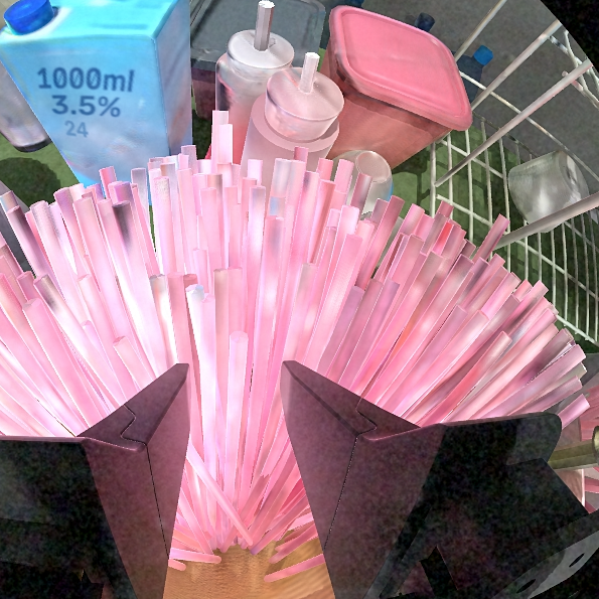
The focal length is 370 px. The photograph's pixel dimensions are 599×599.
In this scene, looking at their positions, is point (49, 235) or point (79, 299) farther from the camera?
point (79, 299)

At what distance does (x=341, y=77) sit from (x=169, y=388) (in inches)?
9.98

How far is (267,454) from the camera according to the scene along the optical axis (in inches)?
7.62

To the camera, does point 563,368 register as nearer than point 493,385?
Yes

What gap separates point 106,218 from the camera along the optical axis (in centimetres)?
12.4

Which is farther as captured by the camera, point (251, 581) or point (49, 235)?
point (251, 581)

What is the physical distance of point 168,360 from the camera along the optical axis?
5.58 inches

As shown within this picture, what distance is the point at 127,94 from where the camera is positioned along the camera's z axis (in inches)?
6.58

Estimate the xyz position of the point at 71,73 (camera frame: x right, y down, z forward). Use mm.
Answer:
(-110, -131, 147)

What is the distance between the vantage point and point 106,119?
0.19 meters

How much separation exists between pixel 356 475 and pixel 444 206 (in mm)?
139

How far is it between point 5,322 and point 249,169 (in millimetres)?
114

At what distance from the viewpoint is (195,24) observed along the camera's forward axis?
0.836 ft

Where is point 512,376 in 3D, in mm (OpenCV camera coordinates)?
(96, 28, 143)

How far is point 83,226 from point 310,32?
0.30 meters

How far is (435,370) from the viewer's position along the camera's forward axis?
0.15m

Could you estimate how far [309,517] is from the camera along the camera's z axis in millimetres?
220
